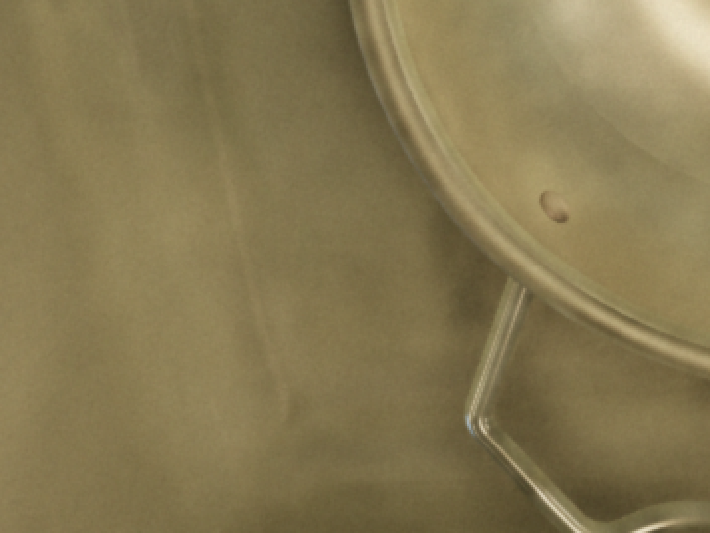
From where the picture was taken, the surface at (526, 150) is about 15.6 cm away.
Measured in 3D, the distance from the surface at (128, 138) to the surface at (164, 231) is 1.4 cm.
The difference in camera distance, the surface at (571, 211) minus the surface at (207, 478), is -3.3 cm.
